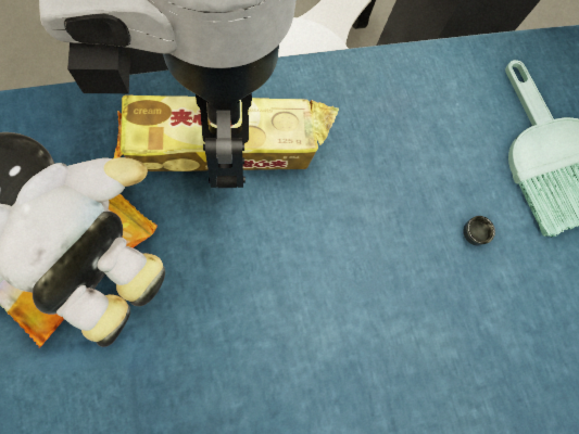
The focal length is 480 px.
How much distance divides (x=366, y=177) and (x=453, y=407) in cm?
22.0

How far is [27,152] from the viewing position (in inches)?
13.53

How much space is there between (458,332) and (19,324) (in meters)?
0.37

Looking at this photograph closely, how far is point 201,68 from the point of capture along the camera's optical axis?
0.28 metres

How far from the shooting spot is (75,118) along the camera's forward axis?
0.44 meters

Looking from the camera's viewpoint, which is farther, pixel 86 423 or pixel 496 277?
pixel 496 277

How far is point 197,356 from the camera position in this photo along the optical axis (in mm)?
396

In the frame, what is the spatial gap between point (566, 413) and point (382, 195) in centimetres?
25.4

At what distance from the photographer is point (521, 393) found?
1.358 feet

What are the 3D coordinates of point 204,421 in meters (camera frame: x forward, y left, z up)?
(0.383, 0.067, -0.163)

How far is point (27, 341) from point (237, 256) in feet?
0.58

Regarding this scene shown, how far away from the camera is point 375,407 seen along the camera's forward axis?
39.9cm

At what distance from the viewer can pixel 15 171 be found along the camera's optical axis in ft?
1.09

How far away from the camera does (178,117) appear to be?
40.5 centimetres

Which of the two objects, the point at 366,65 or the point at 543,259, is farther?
the point at 366,65

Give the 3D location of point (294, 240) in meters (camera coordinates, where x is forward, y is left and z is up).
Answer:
(0.432, -0.005, -0.021)

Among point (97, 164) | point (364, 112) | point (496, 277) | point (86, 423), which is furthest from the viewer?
point (364, 112)
